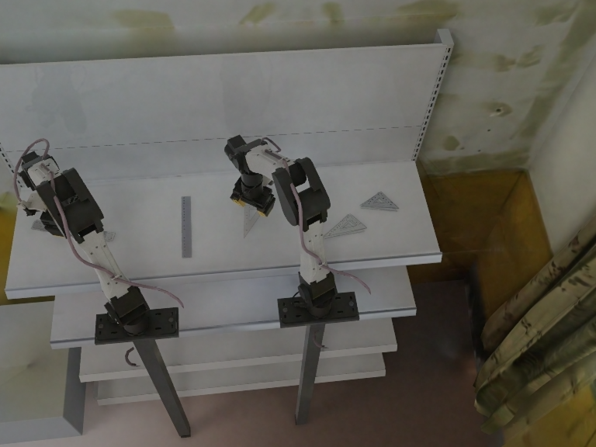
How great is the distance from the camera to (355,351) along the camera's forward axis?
7.586 feet

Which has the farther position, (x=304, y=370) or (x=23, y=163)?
(x=304, y=370)

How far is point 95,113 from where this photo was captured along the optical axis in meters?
1.596

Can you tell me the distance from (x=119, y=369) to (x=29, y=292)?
697mm

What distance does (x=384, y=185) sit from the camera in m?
1.863

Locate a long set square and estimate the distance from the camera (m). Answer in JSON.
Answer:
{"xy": [359, 225], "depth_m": 1.769}

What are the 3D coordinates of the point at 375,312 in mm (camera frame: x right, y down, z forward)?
(259, 295, 2013)

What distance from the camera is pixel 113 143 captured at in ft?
5.577

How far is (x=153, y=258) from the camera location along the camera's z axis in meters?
1.691

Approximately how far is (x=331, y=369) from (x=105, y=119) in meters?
1.446

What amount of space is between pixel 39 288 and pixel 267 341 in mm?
937

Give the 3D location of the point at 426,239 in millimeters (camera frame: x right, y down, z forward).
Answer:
(373, 46, 1762)

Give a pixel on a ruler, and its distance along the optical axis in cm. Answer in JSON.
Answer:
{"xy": [186, 209], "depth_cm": 178.2}

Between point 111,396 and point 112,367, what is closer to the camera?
point 112,367

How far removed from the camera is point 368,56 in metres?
1.540

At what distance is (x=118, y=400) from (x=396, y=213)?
1.419 metres

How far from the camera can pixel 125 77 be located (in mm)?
1504

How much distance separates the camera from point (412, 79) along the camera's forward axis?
162.8cm

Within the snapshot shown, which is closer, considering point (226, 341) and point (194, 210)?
point (194, 210)
